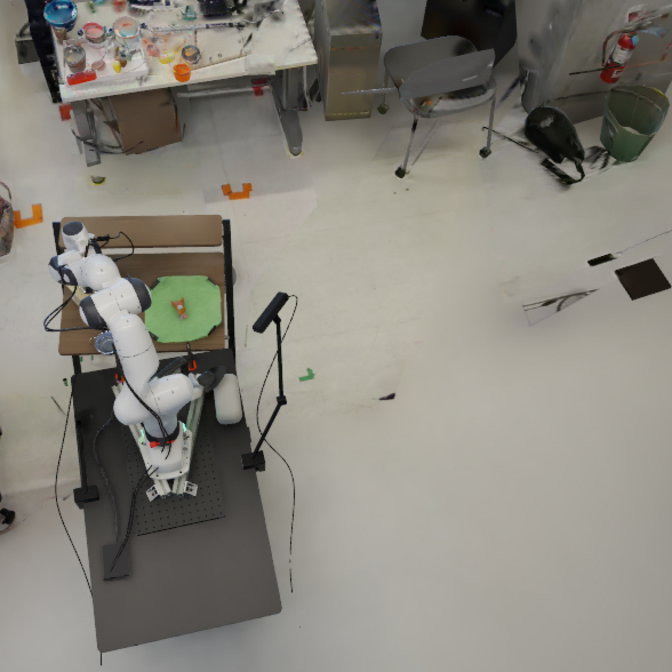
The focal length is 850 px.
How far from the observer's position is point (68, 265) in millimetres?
2810

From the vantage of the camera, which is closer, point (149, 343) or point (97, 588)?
point (149, 343)

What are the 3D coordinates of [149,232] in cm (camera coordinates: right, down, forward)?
(-73.6, -40.7, 336.3)

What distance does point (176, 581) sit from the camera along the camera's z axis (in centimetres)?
283.8

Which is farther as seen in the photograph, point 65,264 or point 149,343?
point 65,264

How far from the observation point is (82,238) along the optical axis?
290.2 cm

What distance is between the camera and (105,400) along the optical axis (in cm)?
311.9

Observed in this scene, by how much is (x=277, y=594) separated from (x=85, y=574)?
0.990m

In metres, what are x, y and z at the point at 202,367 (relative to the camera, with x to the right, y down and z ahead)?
(-0.501, 0.118, 3.208)

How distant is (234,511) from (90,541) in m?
0.491

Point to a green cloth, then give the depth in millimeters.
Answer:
(164, 316), 3333 millimeters

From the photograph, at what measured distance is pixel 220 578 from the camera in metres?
2.851

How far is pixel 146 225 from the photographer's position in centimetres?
337.8

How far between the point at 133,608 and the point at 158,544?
0.722 ft

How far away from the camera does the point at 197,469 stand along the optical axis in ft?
9.874

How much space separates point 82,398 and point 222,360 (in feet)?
1.721

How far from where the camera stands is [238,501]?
297.9cm

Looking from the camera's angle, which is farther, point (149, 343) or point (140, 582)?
point (140, 582)
